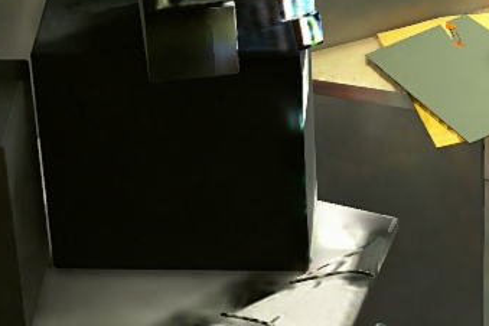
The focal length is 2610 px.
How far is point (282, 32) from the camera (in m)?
3.888
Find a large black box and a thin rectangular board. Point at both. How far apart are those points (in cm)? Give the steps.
Large black box: at (146, 205), depth ~ 398.9 cm
Thin rectangular board: at (420, 62), depth ~ 423.5 cm
Difference in the image plane ~ 46.8 cm
Depth difference = 423.5 - 398.9 = 24.6 cm
Straight-line distance = sqrt(difference in the image plane**2 + depth difference**2) = sqrt(46.8**2 + 24.6**2) = 52.9 cm
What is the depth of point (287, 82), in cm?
386.0
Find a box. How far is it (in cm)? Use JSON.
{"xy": [188, 41], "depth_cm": 375.0}
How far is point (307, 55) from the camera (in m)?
3.984
